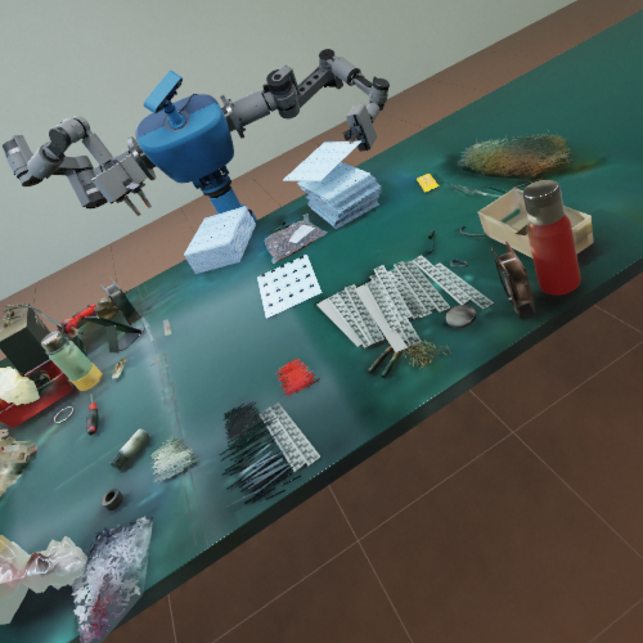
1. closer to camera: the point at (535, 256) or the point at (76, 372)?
The point at (535, 256), I think.
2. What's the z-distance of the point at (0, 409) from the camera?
The depth is 176 centimeters.
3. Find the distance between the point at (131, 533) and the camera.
The point at (131, 533) sits about 121 centimeters away.
